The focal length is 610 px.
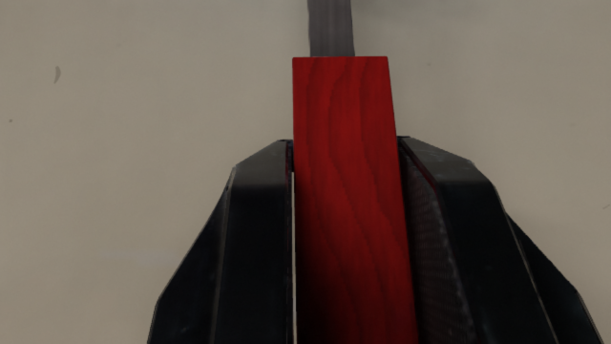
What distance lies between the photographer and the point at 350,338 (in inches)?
3.12

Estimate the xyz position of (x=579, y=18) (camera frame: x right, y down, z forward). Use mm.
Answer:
(79, -44, 177)

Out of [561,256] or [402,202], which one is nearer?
[402,202]

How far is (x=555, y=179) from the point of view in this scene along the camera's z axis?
15.1 centimetres

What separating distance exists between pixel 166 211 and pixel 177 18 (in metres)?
0.062

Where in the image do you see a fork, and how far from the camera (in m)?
(366, 274), 0.084 m

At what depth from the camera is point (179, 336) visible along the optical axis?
65 mm

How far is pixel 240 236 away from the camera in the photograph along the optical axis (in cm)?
6.8

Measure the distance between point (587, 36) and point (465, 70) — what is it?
0.125 feet

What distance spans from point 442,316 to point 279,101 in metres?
0.102

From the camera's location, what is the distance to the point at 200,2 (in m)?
0.181

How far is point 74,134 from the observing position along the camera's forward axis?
0.157 metres

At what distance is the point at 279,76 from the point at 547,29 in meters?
0.078

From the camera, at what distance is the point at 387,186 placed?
90mm

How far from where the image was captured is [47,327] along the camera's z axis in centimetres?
13.2

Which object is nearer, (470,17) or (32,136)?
(32,136)

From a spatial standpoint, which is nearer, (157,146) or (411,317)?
(411,317)

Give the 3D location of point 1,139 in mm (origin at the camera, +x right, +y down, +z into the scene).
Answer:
(-78, -8, 157)
